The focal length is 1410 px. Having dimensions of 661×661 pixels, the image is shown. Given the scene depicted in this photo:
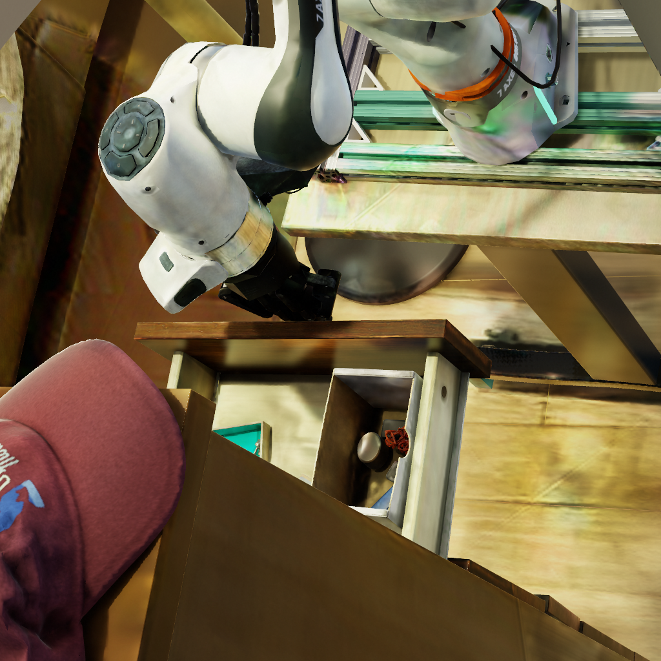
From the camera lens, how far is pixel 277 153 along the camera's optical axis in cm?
117.5

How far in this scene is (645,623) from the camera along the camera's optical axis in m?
2.219

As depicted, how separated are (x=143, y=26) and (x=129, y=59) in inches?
3.32

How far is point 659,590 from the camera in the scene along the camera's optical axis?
87.69 inches

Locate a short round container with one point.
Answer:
[368,449]

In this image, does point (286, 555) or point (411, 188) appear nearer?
point (286, 555)

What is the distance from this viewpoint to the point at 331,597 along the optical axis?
3.554ft

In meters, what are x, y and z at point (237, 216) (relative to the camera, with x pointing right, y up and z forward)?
(-0.082, 0.100, 1.236)

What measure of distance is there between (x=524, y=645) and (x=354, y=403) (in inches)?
12.19

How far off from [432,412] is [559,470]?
1095mm

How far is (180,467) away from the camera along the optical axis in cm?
88.9

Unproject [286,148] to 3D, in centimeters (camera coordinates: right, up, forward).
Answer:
(-3.6, 15.1, 116.9)

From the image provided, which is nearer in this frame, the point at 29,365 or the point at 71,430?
the point at 71,430

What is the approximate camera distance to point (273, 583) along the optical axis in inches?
39.65

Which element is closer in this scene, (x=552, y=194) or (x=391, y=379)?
(x=391, y=379)

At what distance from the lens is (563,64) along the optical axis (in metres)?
1.699

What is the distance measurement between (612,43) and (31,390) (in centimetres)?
103.4

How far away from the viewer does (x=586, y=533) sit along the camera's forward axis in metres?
2.313
